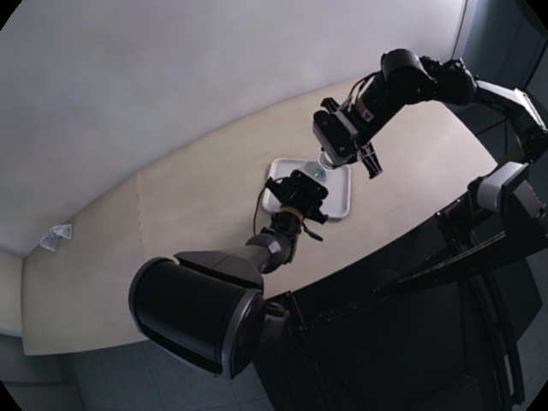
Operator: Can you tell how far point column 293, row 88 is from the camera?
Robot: 84.8 centimeters
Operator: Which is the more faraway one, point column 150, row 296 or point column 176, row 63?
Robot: point column 176, row 63
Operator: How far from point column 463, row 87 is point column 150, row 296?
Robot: 38.8 centimeters
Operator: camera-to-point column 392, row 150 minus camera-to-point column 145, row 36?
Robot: 23.7 centimeters
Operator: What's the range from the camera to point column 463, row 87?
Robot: 18.0 centimeters
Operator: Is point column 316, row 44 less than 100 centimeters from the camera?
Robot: yep
